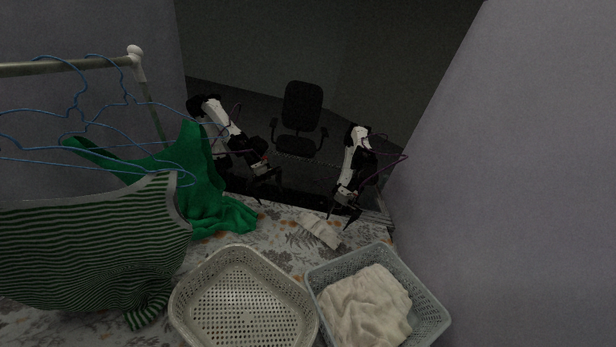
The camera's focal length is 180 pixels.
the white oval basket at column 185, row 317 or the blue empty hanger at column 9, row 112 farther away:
white oval basket
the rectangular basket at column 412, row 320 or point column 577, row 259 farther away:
rectangular basket at column 412, row 320
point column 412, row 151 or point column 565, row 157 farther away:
point column 412, row 151
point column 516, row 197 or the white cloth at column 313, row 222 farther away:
white cloth at column 313, row 222
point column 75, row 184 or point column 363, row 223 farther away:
point column 363, row 223
